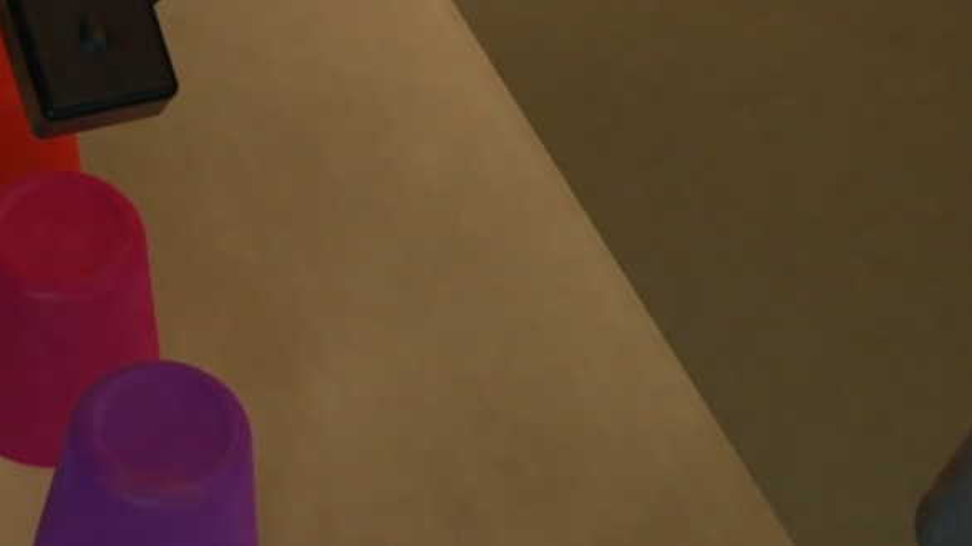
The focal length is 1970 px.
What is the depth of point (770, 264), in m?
1.794
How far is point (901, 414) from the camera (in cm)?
171.7
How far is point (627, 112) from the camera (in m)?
1.879
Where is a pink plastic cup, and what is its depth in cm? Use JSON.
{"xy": [34, 297], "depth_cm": 62.4}
